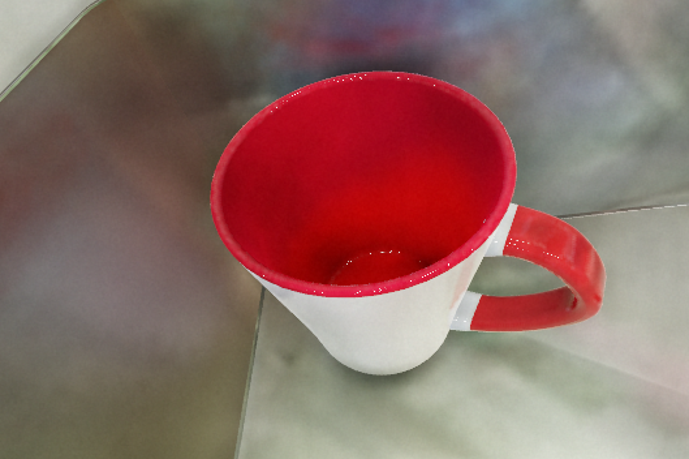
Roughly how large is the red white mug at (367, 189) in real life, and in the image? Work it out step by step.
True size ≈ 12.2 cm
Edge pixels: (294, 91), (472, 331)
Size in pixels = √((472 − 294)² + (331 − 91)²) = 299 px
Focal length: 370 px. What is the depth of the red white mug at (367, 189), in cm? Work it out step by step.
Depth = focal length × true size ÷ size in pixels = 370 × 12.2 ÷ 299 = 15.1 cm
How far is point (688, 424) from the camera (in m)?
0.16
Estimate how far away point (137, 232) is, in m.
0.12
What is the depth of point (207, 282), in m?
0.16
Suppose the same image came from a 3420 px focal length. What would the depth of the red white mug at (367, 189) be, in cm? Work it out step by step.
Depth = focal length × true size ÷ size in pixels = 3420 × 12.2 ÷ 299 = 139.5 cm
